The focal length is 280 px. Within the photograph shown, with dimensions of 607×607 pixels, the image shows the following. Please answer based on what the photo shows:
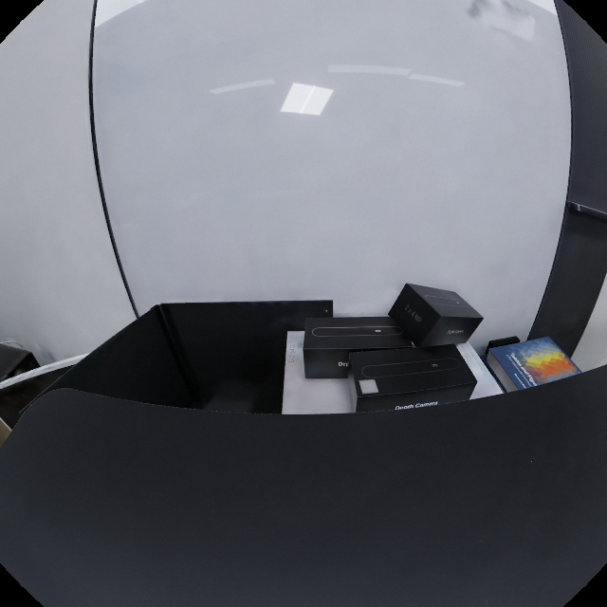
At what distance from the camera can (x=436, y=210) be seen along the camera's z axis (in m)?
0.510

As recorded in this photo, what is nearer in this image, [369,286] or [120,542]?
[120,542]

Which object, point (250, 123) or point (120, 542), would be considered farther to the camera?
point (250, 123)

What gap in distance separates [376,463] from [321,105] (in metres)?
0.553

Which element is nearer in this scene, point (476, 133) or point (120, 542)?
point (120, 542)

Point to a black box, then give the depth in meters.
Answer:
(321, 361), 0.486 meters

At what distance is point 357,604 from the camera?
0.079 metres

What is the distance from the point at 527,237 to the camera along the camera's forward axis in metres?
0.505

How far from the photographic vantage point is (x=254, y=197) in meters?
0.533

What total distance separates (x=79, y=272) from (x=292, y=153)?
732 mm

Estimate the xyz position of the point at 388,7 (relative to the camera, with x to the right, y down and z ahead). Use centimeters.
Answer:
(16.7, -58.4, 29.4)

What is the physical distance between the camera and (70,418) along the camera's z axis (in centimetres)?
18.4

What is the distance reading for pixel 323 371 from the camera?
49.8cm

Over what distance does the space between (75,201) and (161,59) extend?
44.5 centimetres

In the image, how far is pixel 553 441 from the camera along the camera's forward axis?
5.35 inches

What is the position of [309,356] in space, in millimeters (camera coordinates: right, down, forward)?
(11, 93, 481)

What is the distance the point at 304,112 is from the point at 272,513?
57.9 cm

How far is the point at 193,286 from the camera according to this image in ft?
2.139
